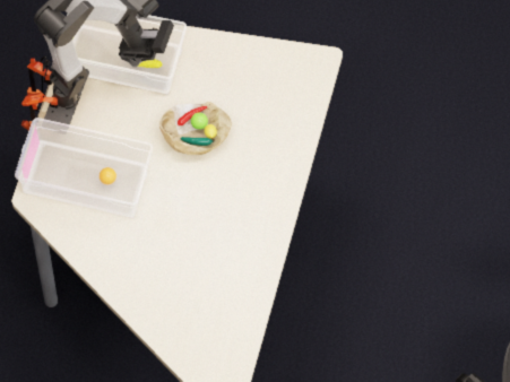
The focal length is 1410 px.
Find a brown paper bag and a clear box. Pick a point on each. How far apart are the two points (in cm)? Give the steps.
Brown paper bag: at (173, 113), depth ≈ 370.9 cm
Clear box: at (67, 161), depth ≈ 368.4 cm
Offset in the image plane ≈ 30.5 cm
Depth offset = 370.9 − 368.4 = 2.5 cm
Straight-line distance = √(offset in the image plane² + depth offset²) = √(30.5² + 2.5²) = 30.6 cm
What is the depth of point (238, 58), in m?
3.823
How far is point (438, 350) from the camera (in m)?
4.125
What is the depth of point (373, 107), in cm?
454.9
